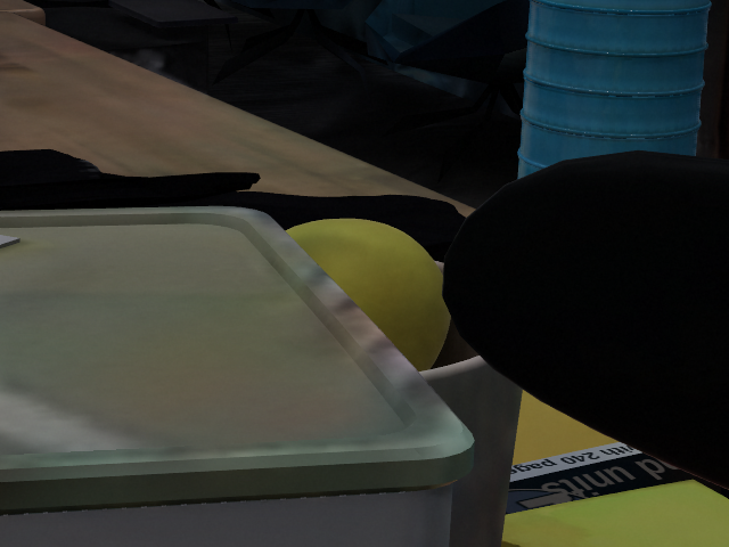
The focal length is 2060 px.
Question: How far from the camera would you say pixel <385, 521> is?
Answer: 0.222 m

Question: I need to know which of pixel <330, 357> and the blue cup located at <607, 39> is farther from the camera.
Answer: the blue cup located at <607, 39>

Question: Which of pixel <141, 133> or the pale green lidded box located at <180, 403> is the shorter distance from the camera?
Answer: the pale green lidded box located at <180, 403>

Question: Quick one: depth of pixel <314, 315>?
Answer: 0.273 m

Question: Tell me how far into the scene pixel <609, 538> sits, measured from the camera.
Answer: 0.504 m

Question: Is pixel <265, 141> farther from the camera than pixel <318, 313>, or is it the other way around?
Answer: pixel <265, 141>

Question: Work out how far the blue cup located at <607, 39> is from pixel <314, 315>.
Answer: 0.539 m

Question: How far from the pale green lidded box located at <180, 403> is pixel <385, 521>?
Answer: 0.030 m

